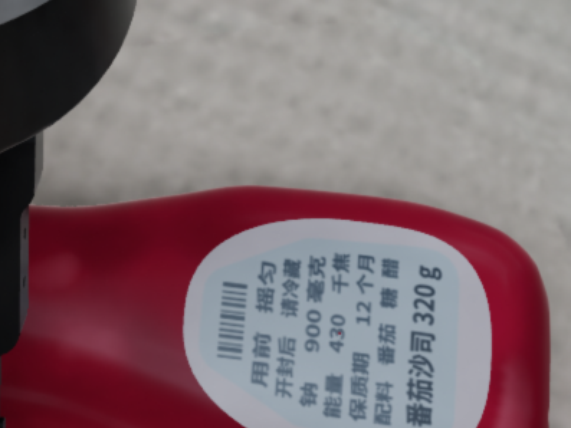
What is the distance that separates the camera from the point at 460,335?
2.010ft

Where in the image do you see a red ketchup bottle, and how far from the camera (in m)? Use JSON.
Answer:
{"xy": [413, 313], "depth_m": 0.613}

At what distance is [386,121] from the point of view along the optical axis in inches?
27.08

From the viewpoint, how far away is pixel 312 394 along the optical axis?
1.968 ft

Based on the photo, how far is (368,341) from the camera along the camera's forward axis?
60.8 cm

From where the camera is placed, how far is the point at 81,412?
59.5cm

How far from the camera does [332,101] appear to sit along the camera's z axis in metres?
0.688

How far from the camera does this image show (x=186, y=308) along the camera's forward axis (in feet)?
1.985
